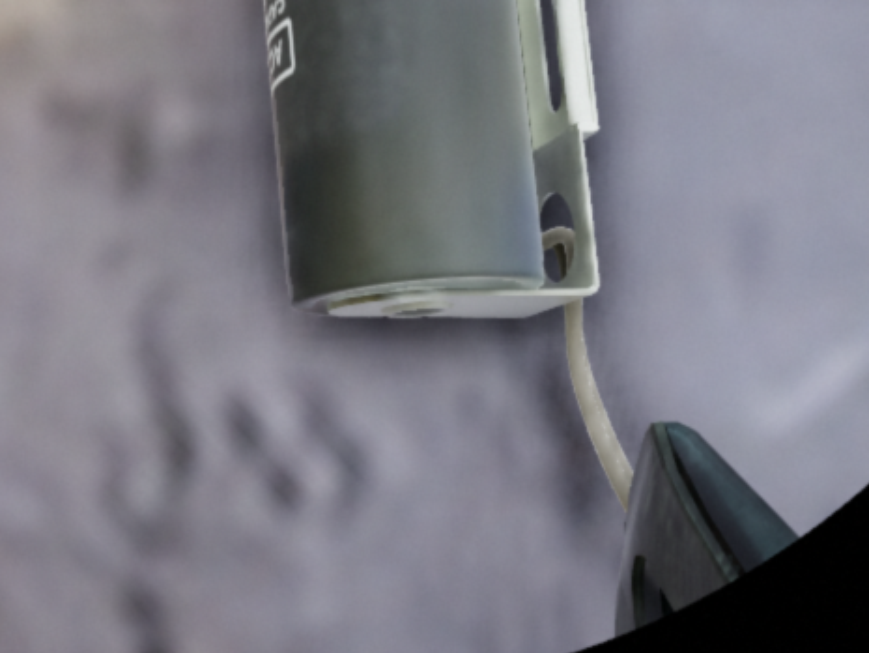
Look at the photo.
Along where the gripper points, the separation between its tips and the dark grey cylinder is 47mm.
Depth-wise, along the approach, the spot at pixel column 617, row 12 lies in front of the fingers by 93mm.
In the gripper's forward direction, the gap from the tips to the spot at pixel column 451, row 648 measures 23mm.
